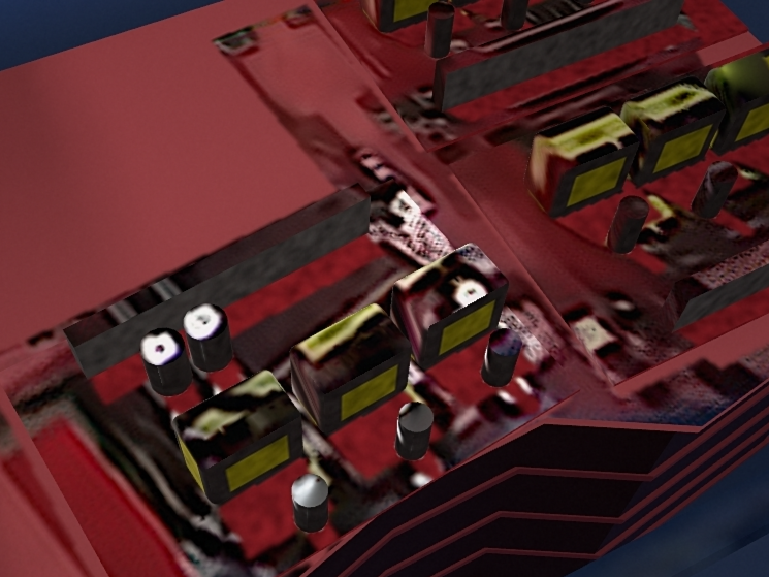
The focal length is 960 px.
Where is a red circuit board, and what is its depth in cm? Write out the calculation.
Pixel: (323, 351)
Edge pixels: (73, 513), (488, 257)
Apparent span = sqrt((488 - 73)^2 + (513 - 257)^2) = 488 px
Actual span: about 17.3 cm
Distance from the camera = focal length * actual span / apparent span = 960 * 17.3 / 488 = 34.0 cm
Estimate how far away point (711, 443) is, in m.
0.443
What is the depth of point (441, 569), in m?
0.468
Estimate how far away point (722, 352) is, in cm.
37.2
